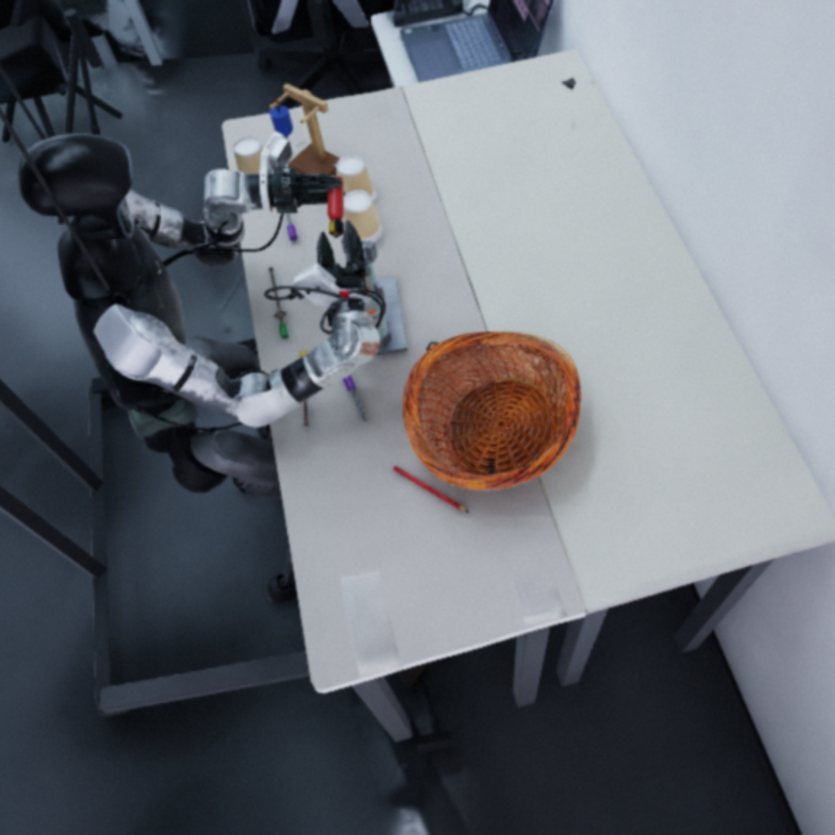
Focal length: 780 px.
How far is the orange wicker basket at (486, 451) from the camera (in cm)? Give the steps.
True span ≈ 26.8 cm
Opposite edges: (403, 410), (579, 410)
Span in the image = 579 - 403 = 176 px
Depth = focal length × true span / span in the image = 780 × 26.8 / 176 = 118.8 cm
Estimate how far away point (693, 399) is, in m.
1.269
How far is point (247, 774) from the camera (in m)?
1.740
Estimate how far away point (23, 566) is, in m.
2.020
